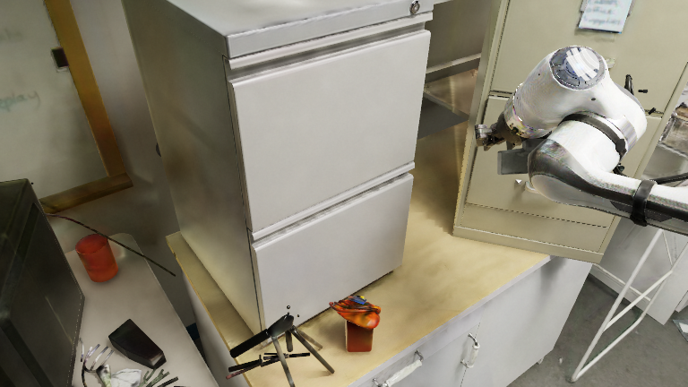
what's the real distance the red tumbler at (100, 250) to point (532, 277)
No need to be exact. 123 centimetres
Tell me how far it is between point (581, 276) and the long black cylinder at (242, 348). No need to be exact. 129 centimetres
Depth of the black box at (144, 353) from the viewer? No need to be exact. 116 centimetres
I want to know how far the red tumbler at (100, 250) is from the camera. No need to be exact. 133 centimetres
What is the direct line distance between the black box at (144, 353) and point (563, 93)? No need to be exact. 108 centimetres
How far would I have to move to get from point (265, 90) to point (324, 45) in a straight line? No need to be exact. 11 centimetres
